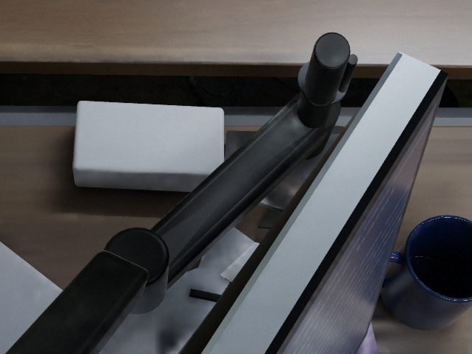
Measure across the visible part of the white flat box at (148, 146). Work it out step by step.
Physical size: about 14.2 cm
Edges: (74, 143), (224, 150)
Apparent size = sqrt((224 - 74)^2 + (150 - 143)^2) = 150 px
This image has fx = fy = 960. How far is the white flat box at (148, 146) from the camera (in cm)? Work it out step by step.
Depth = focal length * physical size / apparent size = 960 * 14.2 / 150 = 90.9 cm
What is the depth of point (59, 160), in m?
0.945
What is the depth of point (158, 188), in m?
0.927
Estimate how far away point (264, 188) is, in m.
0.836
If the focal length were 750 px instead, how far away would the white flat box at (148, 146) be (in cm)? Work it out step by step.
Depth = focal length * physical size / apparent size = 750 * 14.2 / 150 = 71.0 cm
